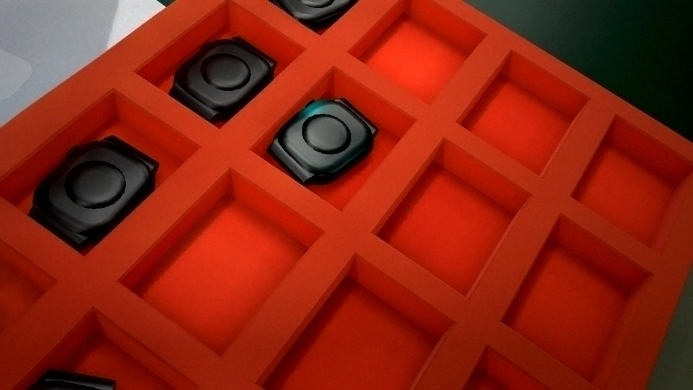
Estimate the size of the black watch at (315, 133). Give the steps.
True span ≈ 3.9 cm
Edge pixels: (296, 113), (351, 169)
Apparent span = √((351 - 296)² + (169 - 113)²) = 78 px
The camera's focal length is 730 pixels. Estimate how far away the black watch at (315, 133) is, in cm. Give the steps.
Depth = focal length × true span / apparent span = 730 × 3.9 / 78 = 36.5 cm
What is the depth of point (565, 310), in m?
0.347
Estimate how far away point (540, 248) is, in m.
0.341
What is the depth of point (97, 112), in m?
0.332
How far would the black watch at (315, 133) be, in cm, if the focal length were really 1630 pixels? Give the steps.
Depth = focal length × true span / apparent span = 1630 × 3.9 / 78 = 81.5 cm
